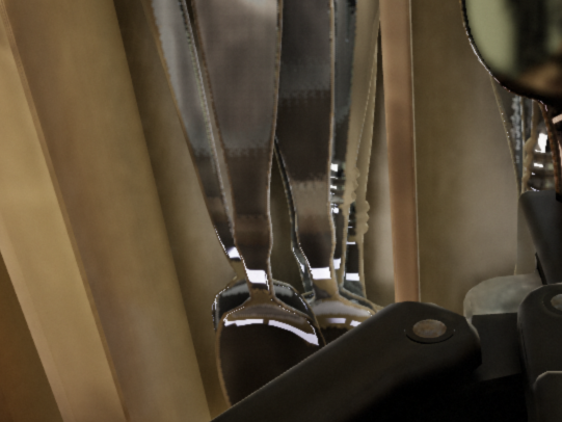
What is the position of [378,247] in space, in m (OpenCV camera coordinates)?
(0.027, 0.010, 0.267)

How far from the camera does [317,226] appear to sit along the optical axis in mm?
238

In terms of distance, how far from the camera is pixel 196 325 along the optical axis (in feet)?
0.96

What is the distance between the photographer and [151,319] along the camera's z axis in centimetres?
25.3

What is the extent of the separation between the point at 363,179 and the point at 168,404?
8.2 centimetres

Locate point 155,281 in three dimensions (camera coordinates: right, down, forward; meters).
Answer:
(-0.032, 0.018, 0.258)

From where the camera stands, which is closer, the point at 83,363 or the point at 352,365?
the point at 352,365

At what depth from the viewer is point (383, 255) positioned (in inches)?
10.57

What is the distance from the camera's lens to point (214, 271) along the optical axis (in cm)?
27.8

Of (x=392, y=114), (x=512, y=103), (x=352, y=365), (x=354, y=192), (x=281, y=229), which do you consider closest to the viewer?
(x=352, y=365)

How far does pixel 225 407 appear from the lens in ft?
1.03

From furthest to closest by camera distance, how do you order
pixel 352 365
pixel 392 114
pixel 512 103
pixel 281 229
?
1. pixel 281 229
2. pixel 512 103
3. pixel 392 114
4. pixel 352 365

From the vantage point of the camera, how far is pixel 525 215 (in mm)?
155

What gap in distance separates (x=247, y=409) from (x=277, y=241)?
0.539ft

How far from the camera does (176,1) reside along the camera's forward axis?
0.21 metres

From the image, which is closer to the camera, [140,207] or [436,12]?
[436,12]

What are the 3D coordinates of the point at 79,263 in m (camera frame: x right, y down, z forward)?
(-0.041, 0.011, 0.205)

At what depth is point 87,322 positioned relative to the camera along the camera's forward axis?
0.21 m

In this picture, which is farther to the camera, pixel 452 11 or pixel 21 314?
pixel 21 314

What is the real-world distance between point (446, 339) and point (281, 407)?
0.075ft

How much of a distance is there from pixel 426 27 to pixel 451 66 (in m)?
0.01

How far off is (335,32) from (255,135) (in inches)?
1.15
